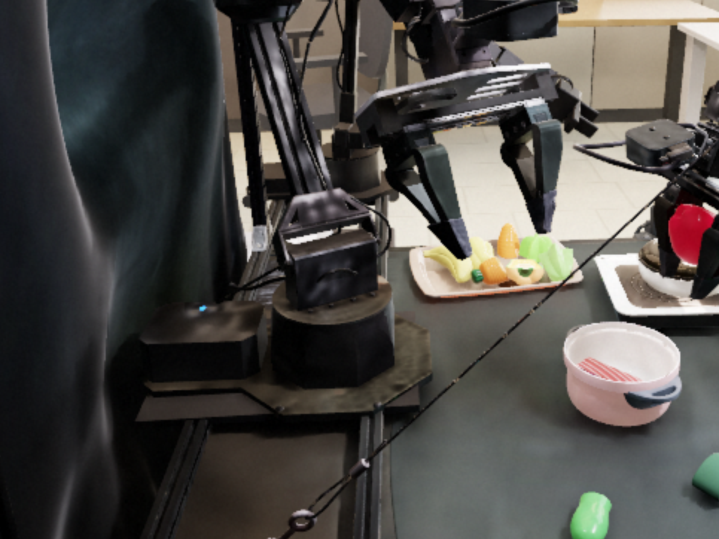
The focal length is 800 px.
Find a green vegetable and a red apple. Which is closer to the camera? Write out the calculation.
Green vegetable: pixel (587, 521), depth: about 63.3 cm
Red apple: pixel (686, 246), depth: about 74.3 cm
Comparison: 63.3 < 74.3
Answer: green vegetable
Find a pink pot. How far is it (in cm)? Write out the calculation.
Location: (648, 365)
Opposite edges: (567, 373), (678, 373)
Apparent size = 678 - 567 = 111 px
Real size: about 10.8 cm
Depth = focal length * real size / apparent size = 800 * 10.8 / 111 = 77.8 cm
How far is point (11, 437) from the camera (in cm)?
44.3
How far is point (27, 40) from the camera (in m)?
0.47
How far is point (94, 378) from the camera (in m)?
0.60
